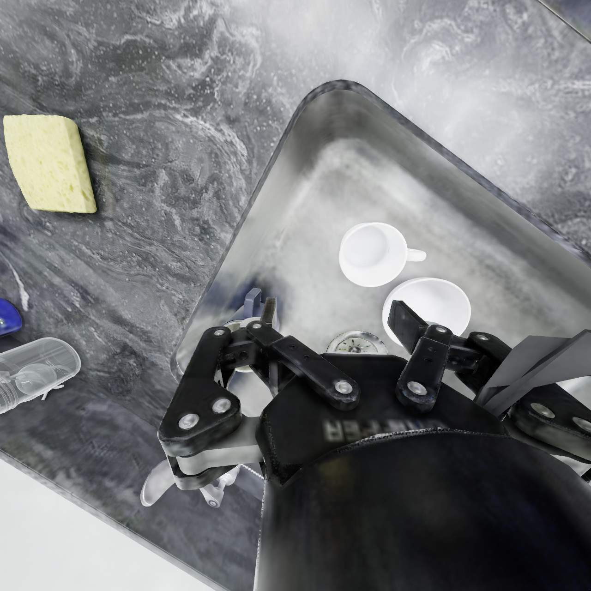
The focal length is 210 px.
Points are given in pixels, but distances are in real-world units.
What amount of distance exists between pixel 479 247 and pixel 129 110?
0.450 metres

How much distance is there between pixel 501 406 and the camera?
0.240ft

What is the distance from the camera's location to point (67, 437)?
0.935 ft

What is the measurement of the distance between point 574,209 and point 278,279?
1.099 ft

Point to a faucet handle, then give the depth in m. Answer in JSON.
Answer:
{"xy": [165, 477], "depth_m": 0.232}

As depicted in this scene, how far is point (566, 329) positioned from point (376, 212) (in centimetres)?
34.7

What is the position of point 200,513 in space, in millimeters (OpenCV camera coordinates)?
(-135, 311, 299)

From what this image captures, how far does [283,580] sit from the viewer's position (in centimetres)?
3.3

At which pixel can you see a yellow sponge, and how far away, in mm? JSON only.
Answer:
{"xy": [47, 159], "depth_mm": 207}

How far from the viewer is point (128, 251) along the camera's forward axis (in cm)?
24.9

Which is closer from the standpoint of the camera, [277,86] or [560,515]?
[560,515]

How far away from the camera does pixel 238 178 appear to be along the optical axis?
201 mm

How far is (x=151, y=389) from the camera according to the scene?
319mm

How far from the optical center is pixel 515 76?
0.485 ft

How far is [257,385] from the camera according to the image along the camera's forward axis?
38.2cm

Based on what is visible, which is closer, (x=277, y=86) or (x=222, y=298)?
(x=277, y=86)

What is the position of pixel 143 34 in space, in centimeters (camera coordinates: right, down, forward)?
(-12.9, -22.2, 17.8)

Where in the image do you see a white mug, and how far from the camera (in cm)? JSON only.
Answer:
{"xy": [386, 248], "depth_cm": 32.6}

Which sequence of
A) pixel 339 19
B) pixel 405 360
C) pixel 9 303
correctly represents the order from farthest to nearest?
1. pixel 9 303
2. pixel 339 19
3. pixel 405 360

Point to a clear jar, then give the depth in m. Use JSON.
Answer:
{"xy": [36, 365], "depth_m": 0.273}

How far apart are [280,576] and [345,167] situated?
1.204ft
